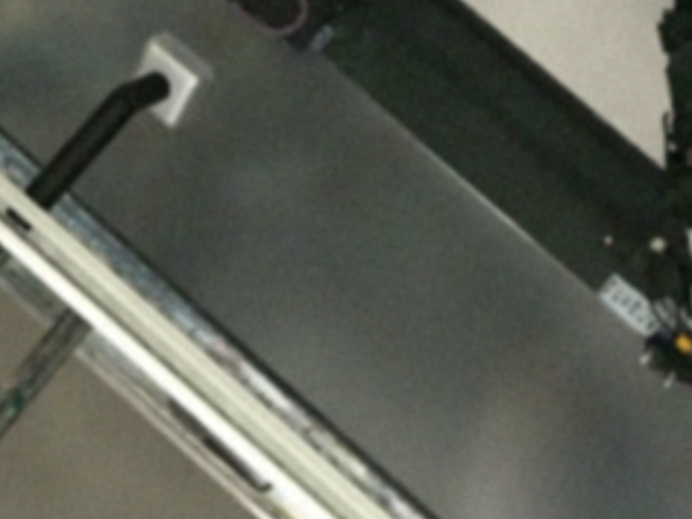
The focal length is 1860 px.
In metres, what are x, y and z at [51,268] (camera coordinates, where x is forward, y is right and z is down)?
(1.029, -0.162, 0.005)

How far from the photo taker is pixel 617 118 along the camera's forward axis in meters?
1.984

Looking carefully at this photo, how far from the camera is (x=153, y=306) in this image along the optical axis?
1.024m

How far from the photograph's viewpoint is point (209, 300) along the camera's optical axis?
204.6cm

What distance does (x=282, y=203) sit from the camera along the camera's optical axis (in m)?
2.040

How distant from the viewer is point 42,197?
40.85 inches

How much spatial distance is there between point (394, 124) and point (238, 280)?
24.0 cm

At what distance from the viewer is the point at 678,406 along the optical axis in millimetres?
1953

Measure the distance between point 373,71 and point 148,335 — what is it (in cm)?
104.3

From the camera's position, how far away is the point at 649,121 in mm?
1978

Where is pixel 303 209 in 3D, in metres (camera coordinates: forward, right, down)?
(2.035, -0.046, -0.054)

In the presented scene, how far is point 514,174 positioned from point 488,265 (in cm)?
10.2

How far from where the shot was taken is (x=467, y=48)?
2019 mm

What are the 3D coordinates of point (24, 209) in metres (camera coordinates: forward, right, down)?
(1.034, -0.177, -0.027)

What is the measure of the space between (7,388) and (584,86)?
710 millimetres

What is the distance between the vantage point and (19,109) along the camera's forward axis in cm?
209.7
